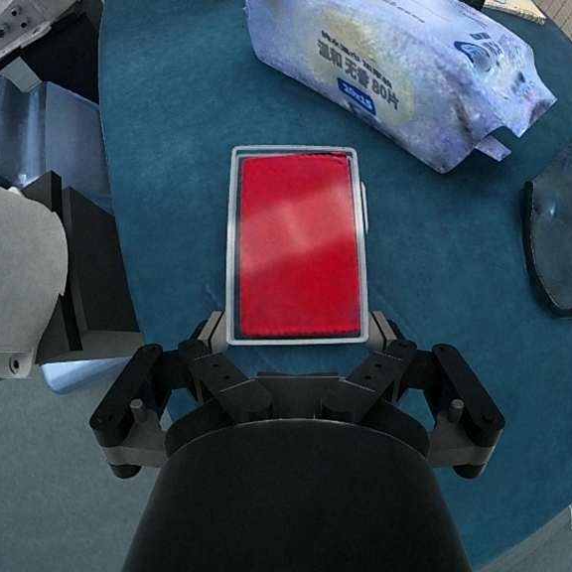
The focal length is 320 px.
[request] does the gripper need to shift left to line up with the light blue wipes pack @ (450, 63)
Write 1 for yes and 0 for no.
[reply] 0
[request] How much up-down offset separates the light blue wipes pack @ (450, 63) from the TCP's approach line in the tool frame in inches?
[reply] Up: 6.3 inches
